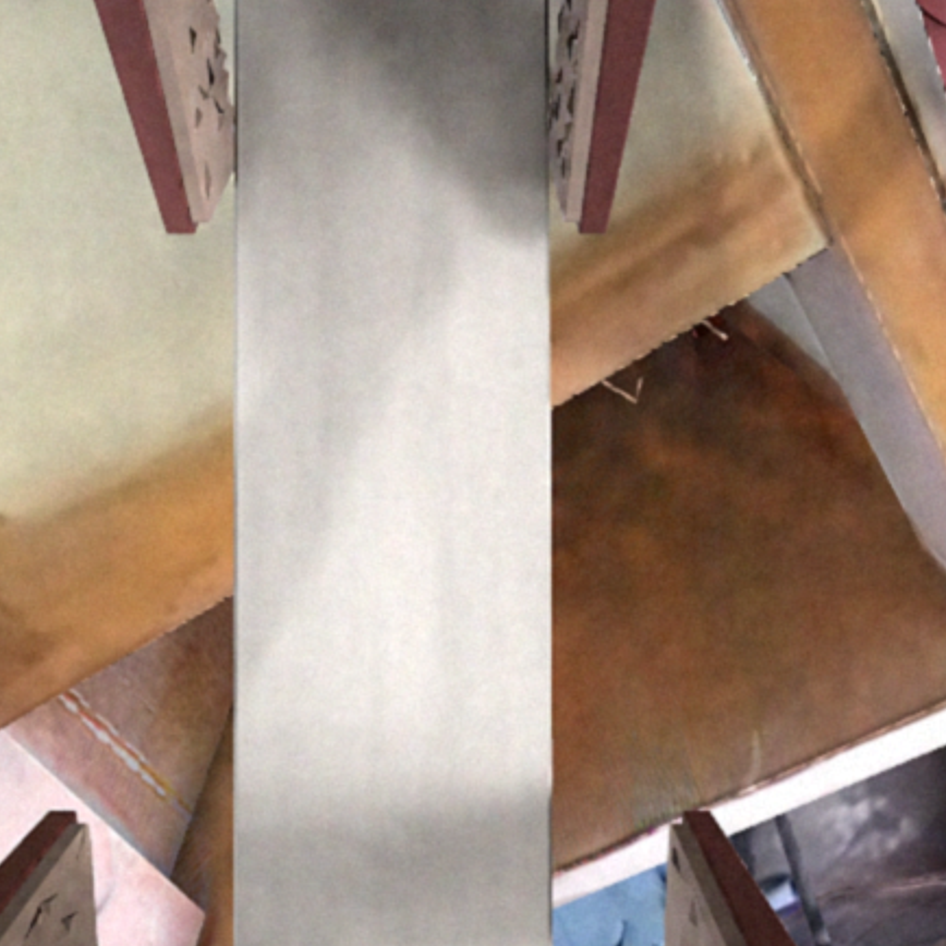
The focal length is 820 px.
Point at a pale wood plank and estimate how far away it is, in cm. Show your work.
Location: (452, 227)
Endpoints: (233, 467), (551, 467)
Size in the image = 551 - 233 = 318 px
Actual size ≈ 4.5 cm
Depth = focal length · actual size / size in the image = 820 · 4.5 / 318 = 11.6 cm
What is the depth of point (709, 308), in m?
0.206
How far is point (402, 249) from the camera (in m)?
0.117
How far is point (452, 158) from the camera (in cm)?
11.7
